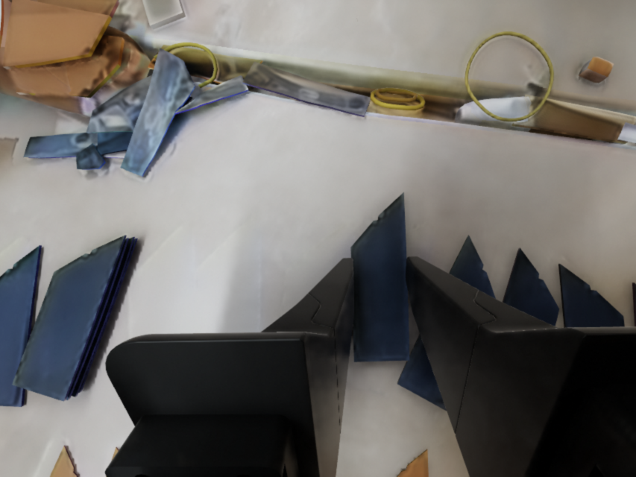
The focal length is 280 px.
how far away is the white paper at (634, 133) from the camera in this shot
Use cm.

10.5

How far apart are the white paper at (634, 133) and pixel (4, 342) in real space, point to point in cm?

28.1

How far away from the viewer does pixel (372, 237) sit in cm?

11.3

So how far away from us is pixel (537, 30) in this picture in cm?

11.5

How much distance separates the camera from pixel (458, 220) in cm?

11.3

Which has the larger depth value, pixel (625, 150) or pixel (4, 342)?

pixel (4, 342)

